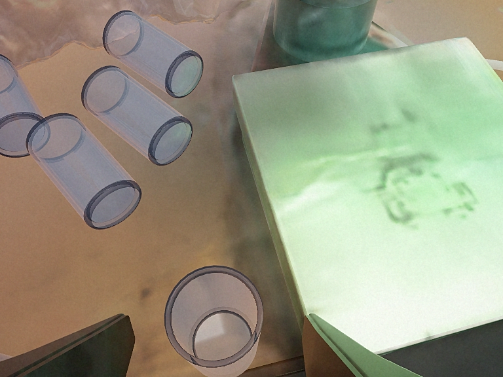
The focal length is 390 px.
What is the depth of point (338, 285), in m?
0.135
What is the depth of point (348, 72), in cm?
18.7
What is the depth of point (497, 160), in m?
0.162
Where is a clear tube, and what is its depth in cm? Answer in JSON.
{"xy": [211, 299], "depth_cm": 15.2}
